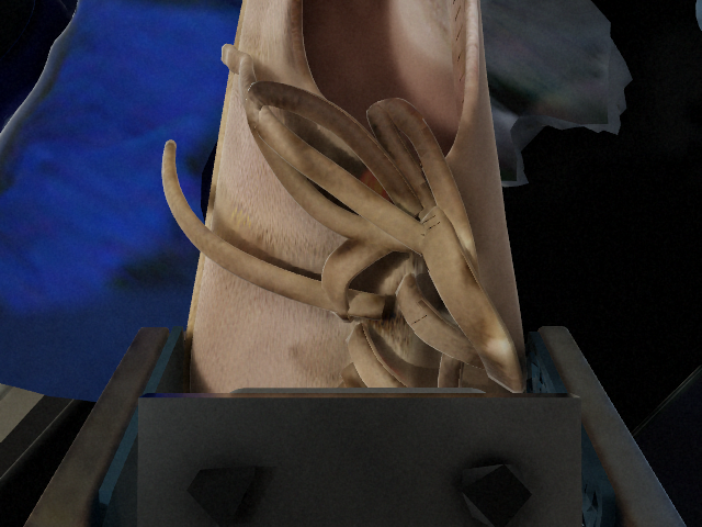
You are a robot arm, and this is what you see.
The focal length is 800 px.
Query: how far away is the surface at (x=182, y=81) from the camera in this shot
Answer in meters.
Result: Around 0.27 m
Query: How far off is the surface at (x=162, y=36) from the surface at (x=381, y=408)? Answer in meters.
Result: Around 0.25 m
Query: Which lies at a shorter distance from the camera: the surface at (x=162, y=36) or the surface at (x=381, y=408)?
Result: The surface at (x=381, y=408)
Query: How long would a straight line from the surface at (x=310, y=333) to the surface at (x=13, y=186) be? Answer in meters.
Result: Around 0.19 m
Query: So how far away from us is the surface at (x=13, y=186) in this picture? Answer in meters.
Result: Around 0.29 m
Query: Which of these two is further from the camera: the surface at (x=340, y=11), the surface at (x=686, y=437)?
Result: The surface at (x=686, y=437)
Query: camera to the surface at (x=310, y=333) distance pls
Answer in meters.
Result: Around 0.14 m
